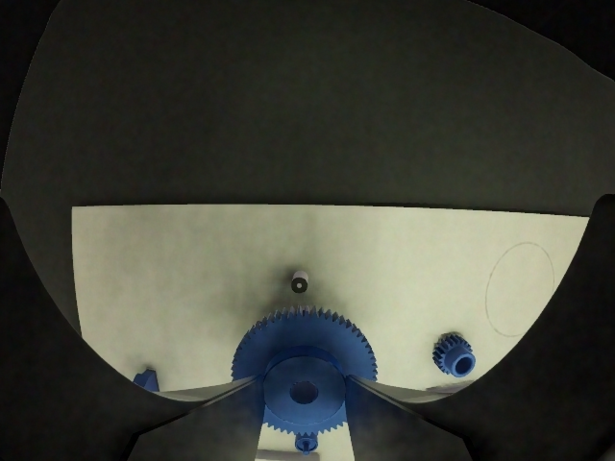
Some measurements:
1. The spot at pixel (433, 171) — depth? Answer in a sentence.
The depth is 6.2 inches.
2. The small blue gear near (456, 351) — depth? Answer in a sentence.
The depth is 5.4 inches.
3. The spot at pixel (335, 225) — depth? Answer in a sentence.
The depth is 6.0 inches.
4. The spot at pixel (337, 96) — depth? Answer in a sentence.
The depth is 6.1 inches.
